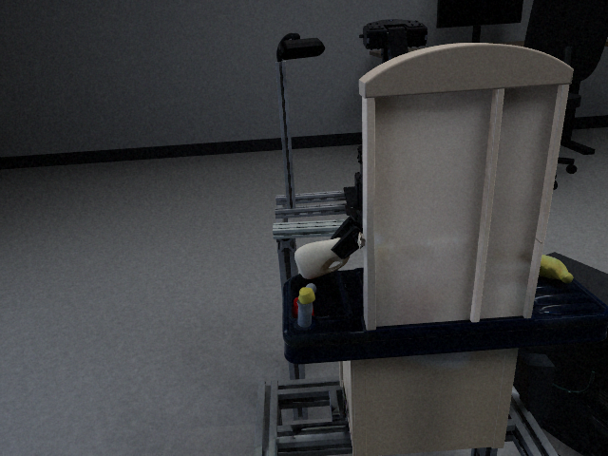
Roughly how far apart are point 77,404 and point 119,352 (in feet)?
0.728

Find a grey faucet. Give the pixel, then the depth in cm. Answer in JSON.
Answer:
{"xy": [306, 293], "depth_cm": 62.8}

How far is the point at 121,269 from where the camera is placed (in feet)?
6.670

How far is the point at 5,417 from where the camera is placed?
125.9cm

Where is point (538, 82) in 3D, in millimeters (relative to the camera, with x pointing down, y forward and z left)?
(-161, 512, -258)

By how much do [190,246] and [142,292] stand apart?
1.371 ft

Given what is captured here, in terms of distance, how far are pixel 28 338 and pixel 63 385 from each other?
0.338 metres

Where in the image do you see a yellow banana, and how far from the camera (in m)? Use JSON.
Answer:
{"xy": [551, 272], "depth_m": 0.712}

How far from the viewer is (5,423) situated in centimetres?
124.0

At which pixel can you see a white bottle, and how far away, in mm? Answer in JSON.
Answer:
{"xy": [310, 256], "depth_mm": 729}

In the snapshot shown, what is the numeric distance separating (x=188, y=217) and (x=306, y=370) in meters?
1.452

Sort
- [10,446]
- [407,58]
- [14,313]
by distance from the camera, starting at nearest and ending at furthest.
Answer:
[407,58] → [10,446] → [14,313]

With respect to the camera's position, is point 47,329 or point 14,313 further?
point 14,313

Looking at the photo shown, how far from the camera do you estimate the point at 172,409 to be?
4.091ft

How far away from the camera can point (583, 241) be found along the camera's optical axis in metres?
2.005

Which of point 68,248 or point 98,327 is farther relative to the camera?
point 68,248

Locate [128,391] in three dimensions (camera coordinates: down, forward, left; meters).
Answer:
(0.465, 1.321, 0.498)

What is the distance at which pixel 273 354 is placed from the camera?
56.42 inches

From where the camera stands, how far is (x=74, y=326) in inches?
64.76

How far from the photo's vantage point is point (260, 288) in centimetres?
180.9
